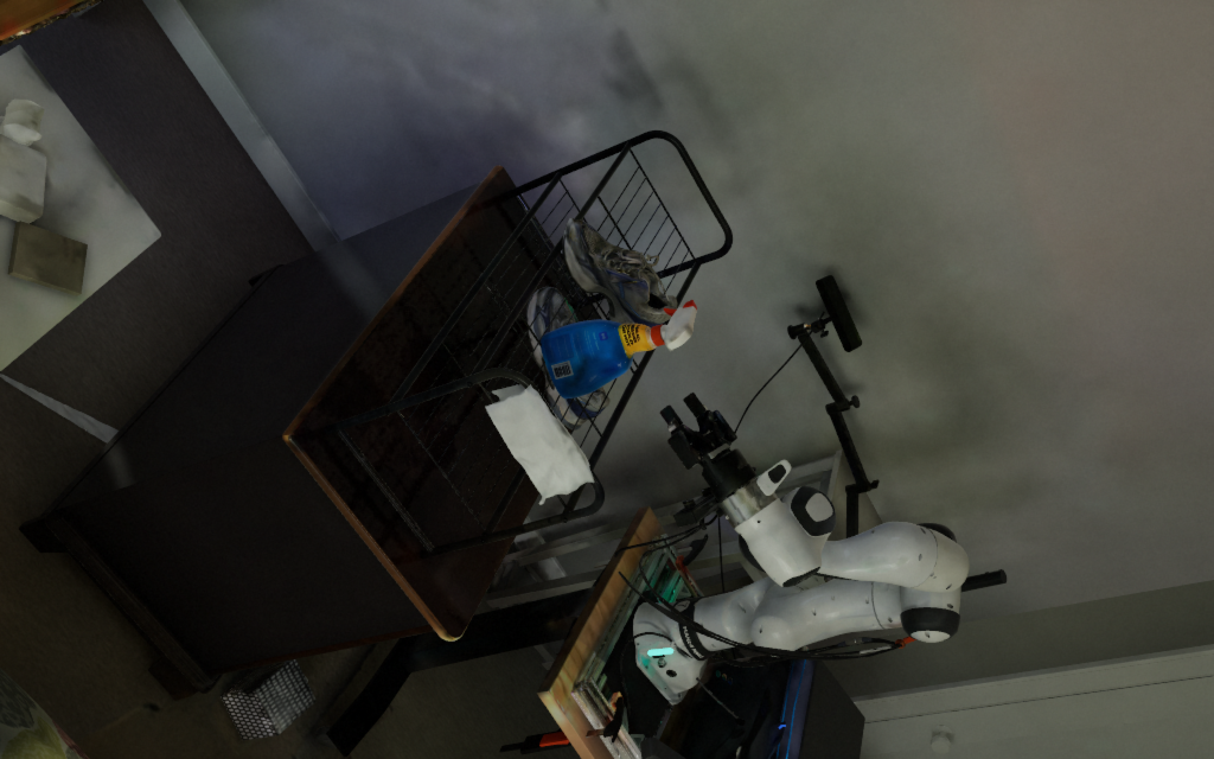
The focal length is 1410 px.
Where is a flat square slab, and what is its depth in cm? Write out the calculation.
Location: (49, 260)
Edges: (11, 247), (83, 270)
Size in pixels = sqrt((83 - 11)^2 + (270 - 247)^2) = 76 px
Real size: about 11.1 cm
Depth = focal length * real size / size in pixels = 1410 * 11.1 / 76 = 205.9 cm
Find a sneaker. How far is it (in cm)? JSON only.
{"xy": [592, 250], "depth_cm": 244.5}
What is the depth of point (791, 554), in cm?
222.3
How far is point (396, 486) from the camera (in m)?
2.447
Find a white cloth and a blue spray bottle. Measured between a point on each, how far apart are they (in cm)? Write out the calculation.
White cloth: pixel (535, 422), depth: about 214.9 cm
Blue spray bottle: pixel (594, 356), depth: about 230.8 cm
Difference in the image plane: about 13.6 cm
Depth difference = 230.8 - 214.9 = 15.9 cm
Straight-line distance = sqrt(difference in the image plane^2 + depth difference^2) = sqrt(13.6^2 + 15.9^2) = 20.9 cm
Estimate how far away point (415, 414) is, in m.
2.535
